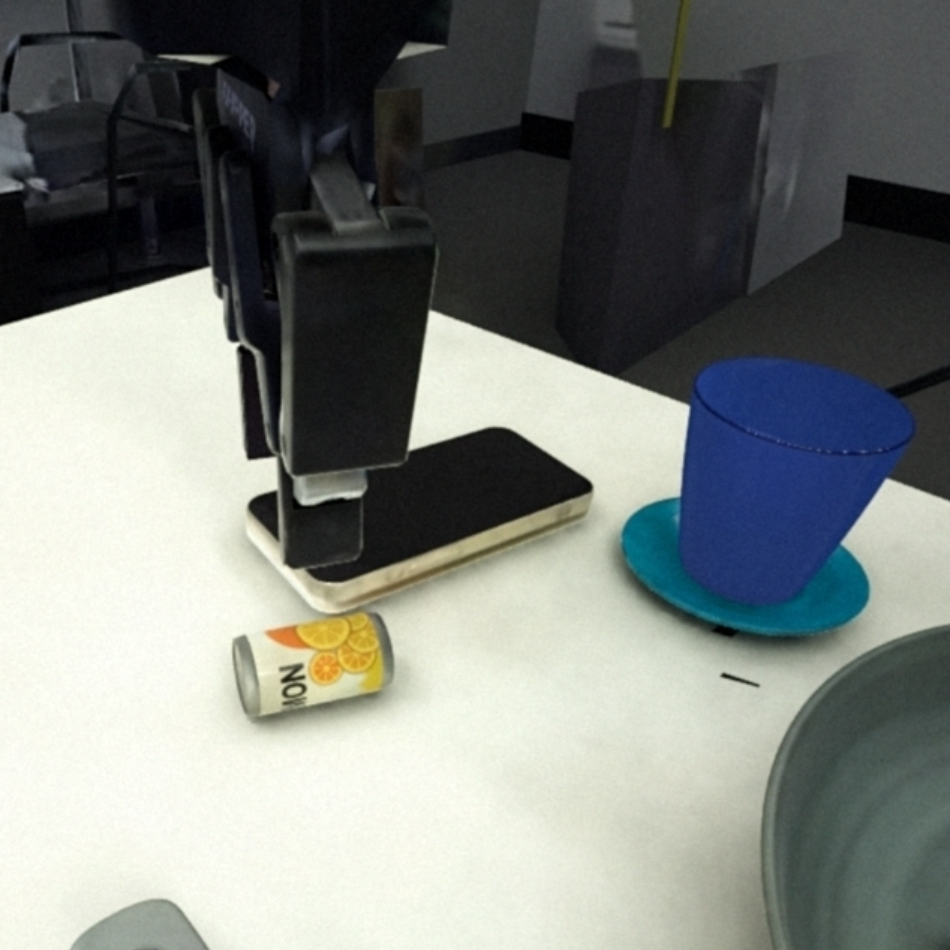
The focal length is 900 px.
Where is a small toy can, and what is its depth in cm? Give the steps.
Pixel: (307, 658)
Endpoints: (235, 678), (392, 647)
Apparent span = sqrt((392 - 235)^2 + (678 - 647)^2) = 160 px
Real span: about 5.5 cm
Distance from the camera = focal length * real span / apparent span = 900 * 5.5 / 160 = 30.9 cm
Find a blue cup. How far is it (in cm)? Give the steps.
Pixel: (740, 541)
Endpoints: (776, 603), (810, 362)
Apparent span = sqrt((810 - 776)^2 + (603 - 362)^2) = 243 px
Real span: about 9.9 cm
Distance from the camera = focal length * real span / apparent span = 900 * 9.9 / 243 = 36.7 cm
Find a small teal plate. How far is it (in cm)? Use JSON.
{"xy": [845, 586], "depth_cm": 36.6}
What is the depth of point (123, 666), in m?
0.326
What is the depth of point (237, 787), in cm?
28.4
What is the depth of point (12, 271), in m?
1.981
